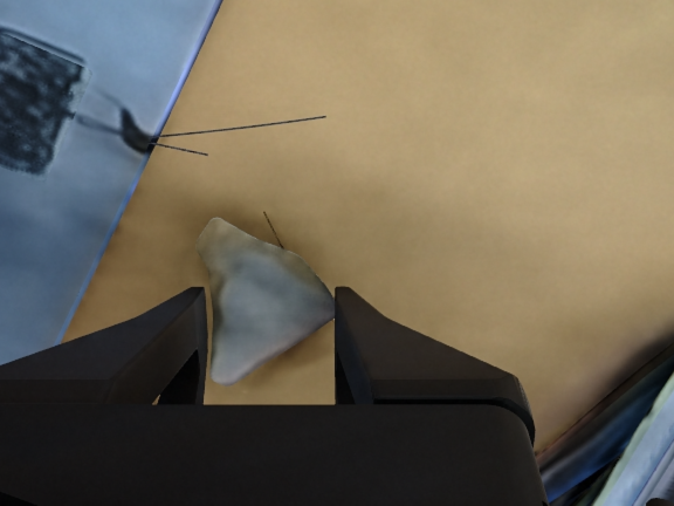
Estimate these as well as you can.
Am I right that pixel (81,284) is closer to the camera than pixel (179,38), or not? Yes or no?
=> no
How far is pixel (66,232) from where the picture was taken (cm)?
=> 20.2
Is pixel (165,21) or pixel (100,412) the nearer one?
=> pixel (100,412)
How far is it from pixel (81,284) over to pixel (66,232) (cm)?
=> 1.5
